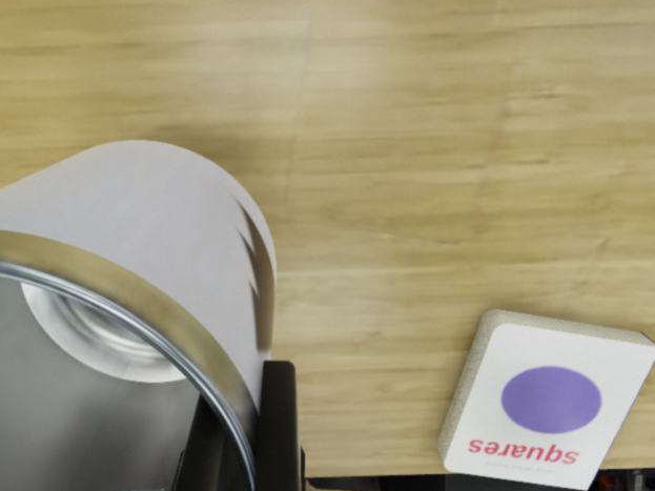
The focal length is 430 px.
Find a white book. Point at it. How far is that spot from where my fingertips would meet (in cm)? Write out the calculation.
Where the fingertips would meet: at (254, 397), depth ≈ 9.3 cm
White book: at (508, 423), depth ≈ 23.4 cm
Ahead = object depth - fingertip depth = 23.4 - 9.3 = 14.1 cm
Right of the fingertips ≈ 12.8 cm
Down from the fingertips ≈ 8.0 cm
Total distance = √(ahead² + right² + down²) = √(14.1² + 12.8² + 8.0²) = 20.7 cm
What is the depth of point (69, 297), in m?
0.06
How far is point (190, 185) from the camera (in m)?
0.11
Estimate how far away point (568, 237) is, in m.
0.22
